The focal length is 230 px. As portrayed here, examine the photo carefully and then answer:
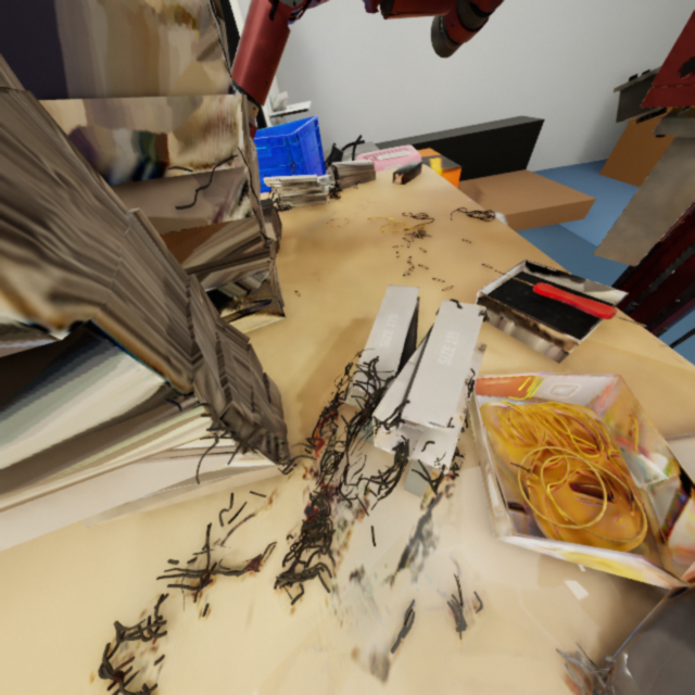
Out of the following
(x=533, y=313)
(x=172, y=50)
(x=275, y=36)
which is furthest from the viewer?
(x=275, y=36)

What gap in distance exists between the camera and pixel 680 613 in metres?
0.100

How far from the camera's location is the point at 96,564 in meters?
0.170

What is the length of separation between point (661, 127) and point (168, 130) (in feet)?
0.887

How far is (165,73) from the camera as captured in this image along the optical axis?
128 millimetres

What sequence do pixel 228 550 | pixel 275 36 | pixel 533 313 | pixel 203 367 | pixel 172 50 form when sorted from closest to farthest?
1. pixel 203 367
2. pixel 172 50
3. pixel 228 550
4. pixel 533 313
5. pixel 275 36

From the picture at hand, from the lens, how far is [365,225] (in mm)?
488

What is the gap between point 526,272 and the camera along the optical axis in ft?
0.948

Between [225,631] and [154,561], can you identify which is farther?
[154,561]

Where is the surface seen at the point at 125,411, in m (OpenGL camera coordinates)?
(-0.068, -0.019, -0.070)

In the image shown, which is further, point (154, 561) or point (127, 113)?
point (154, 561)

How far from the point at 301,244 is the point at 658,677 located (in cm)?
55.9

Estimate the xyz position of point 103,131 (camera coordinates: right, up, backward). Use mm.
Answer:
(-142, 125, -133)

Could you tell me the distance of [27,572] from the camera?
6.78 inches

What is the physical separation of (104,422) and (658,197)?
289 mm

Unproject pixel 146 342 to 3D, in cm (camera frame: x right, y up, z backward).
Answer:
(-5.6, 0.1, -6.3)

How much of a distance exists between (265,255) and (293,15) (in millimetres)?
332

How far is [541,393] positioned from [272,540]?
0.244 metres

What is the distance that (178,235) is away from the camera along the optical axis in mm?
192

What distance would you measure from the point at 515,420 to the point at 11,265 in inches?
9.75

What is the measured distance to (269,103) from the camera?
132.4cm

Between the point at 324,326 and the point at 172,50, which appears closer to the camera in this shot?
the point at 172,50

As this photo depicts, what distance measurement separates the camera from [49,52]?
11.1cm
